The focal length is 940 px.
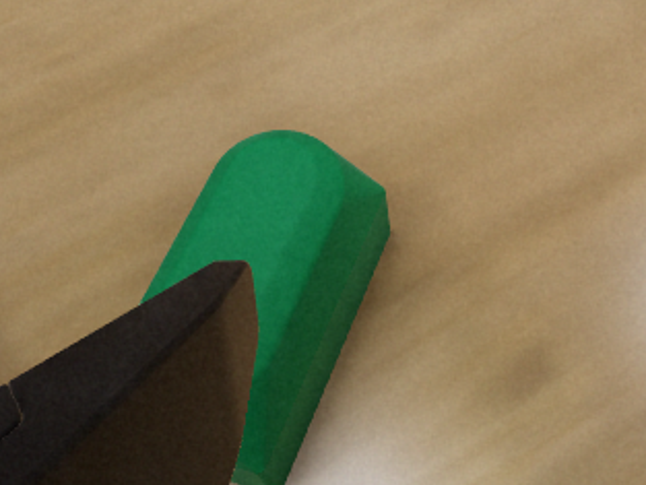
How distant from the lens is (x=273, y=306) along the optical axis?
0.553ft

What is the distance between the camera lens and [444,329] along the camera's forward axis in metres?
0.203

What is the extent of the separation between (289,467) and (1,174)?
10.3 cm

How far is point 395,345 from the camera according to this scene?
20.3cm

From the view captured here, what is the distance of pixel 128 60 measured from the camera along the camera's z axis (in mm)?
248

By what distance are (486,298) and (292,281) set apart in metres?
0.054

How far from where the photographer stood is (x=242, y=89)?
24.0 centimetres

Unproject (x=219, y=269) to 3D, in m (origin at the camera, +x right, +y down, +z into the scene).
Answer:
(-0.011, 0.003, 0.105)

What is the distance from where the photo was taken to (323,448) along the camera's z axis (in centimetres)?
19.5

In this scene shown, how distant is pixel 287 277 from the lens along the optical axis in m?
0.171

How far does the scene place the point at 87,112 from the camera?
242 mm

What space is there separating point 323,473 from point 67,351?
4.54 inches

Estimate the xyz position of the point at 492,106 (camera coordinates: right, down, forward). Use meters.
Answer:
(0.042, -0.034, 0.229)

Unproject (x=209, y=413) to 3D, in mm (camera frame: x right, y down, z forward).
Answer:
(-11, 17, 94)

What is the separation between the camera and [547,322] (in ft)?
0.658
